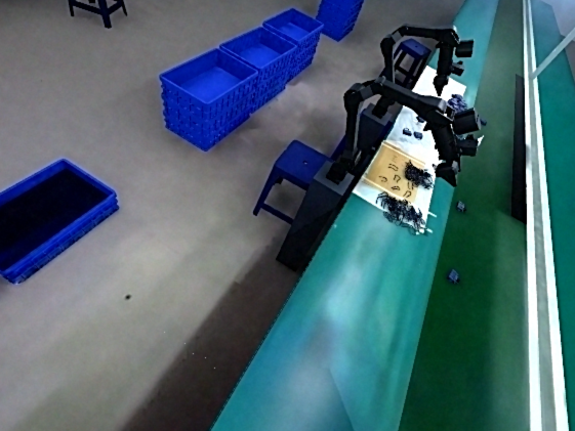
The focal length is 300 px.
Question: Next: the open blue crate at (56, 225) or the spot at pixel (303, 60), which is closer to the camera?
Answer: The open blue crate at (56, 225)

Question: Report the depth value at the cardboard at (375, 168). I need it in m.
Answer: 1.35 meters

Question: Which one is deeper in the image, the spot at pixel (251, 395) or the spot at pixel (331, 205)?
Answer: The spot at pixel (331, 205)

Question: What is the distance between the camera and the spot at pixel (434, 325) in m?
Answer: 0.98 meters

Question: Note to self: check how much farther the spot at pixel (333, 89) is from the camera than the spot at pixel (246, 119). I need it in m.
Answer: 0.60 meters

